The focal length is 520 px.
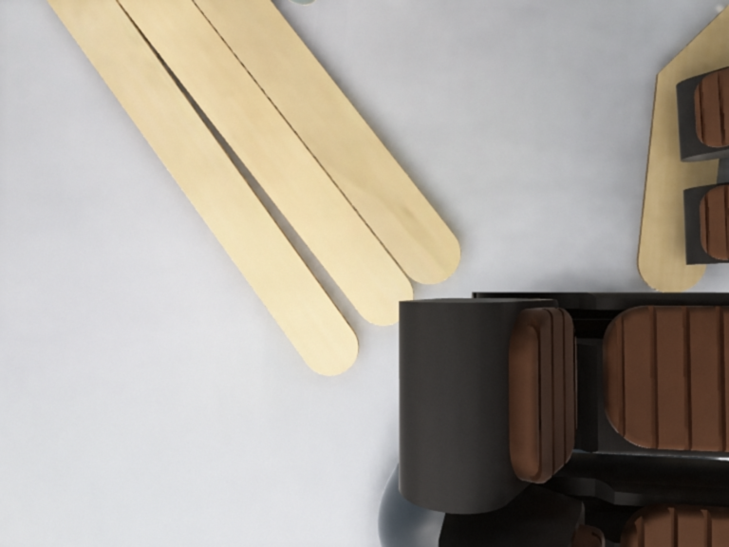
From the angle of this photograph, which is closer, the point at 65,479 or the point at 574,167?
the point at 574,167

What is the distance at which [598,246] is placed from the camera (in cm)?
14.5

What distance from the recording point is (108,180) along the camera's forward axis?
162mm

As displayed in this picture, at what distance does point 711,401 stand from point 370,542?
0.125 m

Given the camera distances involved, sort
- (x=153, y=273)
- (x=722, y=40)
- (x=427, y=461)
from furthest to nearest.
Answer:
1. (x=153, y=273)
2. (x=722, y=40)
3. (x=427, y=461)

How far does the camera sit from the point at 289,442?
161mm

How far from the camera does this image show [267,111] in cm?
15.1

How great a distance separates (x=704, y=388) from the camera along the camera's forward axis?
63 mm

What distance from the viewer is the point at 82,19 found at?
156 millimetres

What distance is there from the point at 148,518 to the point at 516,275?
14.0 cm

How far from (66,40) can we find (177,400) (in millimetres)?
117

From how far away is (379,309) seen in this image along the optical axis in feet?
0.497

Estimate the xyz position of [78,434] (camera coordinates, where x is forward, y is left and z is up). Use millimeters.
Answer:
(170, 94, -53)

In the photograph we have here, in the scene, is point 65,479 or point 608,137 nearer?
point 608,137

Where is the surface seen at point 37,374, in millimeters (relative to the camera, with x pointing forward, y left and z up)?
(171, 107, -33)

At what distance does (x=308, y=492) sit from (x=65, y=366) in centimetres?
8.8

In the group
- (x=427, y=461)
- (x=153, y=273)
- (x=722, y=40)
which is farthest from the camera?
(x=153, y=273)

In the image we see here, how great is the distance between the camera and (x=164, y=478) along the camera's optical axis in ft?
0.550

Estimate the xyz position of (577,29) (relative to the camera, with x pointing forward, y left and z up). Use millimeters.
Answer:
(142, -58, 66)

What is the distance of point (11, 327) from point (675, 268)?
0.203 meters

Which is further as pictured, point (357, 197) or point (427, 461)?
point (357, 197)

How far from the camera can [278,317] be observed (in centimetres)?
15.5

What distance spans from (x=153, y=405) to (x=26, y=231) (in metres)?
0.069
